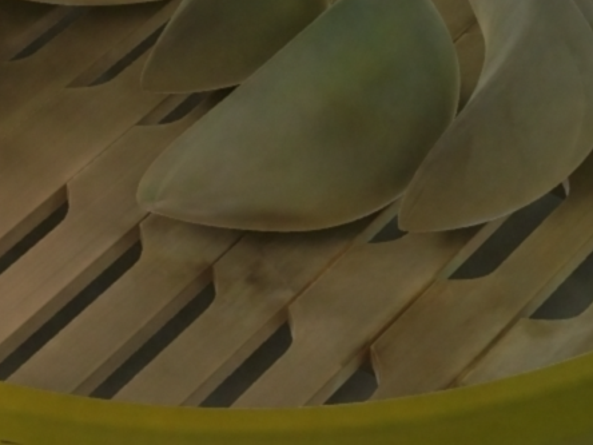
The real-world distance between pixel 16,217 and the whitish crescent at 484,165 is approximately 7 cm.
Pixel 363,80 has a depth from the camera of 45 cm.
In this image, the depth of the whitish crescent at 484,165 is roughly 44 cm.
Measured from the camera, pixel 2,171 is 47 cm away.
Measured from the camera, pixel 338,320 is 45 cm away.
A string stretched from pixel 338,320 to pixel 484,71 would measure 4 cm.
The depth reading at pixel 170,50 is 47 cm.
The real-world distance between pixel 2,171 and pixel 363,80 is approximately 6 cm.
